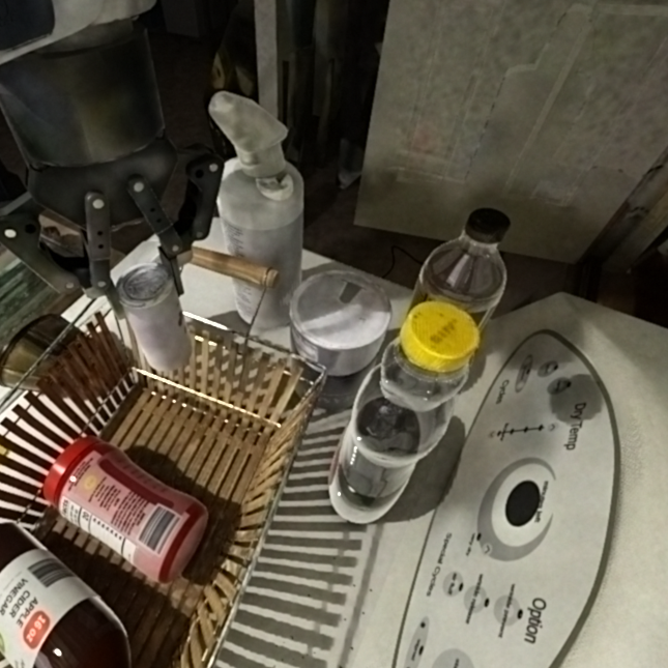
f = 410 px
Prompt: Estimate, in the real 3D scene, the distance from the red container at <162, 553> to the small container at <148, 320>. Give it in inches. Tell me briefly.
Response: approx 6.9in

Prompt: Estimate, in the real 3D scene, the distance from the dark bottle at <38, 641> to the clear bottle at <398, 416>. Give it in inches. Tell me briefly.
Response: approx 10.9in

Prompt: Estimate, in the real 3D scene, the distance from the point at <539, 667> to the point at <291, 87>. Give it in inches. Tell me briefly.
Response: approx 79.3in

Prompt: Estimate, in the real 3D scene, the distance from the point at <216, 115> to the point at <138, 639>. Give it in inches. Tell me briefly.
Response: approx 16.6in

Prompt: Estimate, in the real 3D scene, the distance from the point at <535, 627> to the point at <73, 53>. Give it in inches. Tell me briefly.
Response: approx 14.4in

